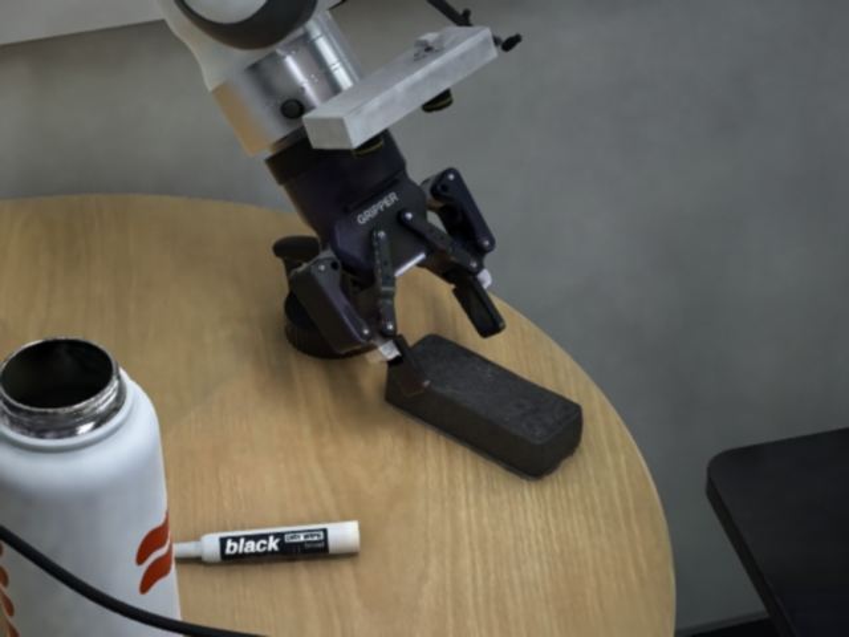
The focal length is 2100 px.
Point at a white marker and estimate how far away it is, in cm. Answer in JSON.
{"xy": [300, 542], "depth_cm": 122.5}
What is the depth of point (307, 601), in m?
1.207
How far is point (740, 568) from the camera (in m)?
2.080
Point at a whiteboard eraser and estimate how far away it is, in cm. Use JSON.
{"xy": [525, 442], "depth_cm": 127.3}
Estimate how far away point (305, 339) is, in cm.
137.9
